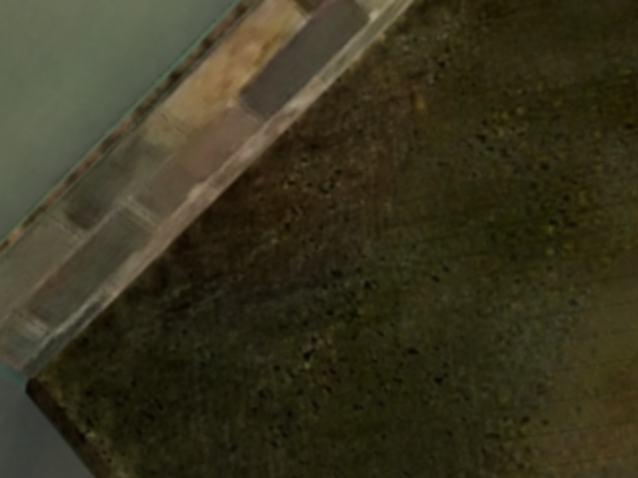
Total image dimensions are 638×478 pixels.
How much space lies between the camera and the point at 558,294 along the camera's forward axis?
1420 millimetres

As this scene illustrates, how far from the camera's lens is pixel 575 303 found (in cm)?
141.2

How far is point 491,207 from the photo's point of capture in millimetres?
1461

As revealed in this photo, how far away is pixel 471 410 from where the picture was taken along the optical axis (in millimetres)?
1416

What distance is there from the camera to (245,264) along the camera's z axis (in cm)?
152.2

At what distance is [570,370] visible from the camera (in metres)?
1.398

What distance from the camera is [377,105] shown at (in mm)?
1524

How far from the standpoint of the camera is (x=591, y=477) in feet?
4.486

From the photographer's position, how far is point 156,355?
1526 millimetres
